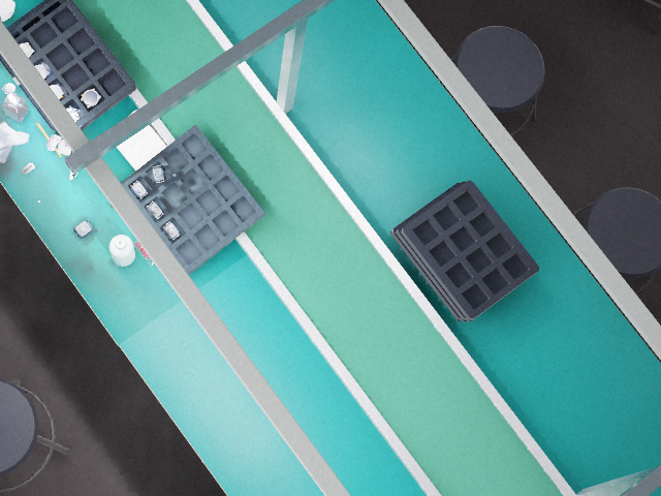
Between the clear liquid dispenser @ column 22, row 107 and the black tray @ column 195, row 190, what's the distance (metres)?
0.59 m
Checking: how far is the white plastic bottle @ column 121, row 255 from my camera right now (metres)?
4.36 m
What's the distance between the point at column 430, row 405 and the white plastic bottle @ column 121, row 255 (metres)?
1.03 m
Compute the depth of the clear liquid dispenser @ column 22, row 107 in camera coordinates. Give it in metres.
4.49 m
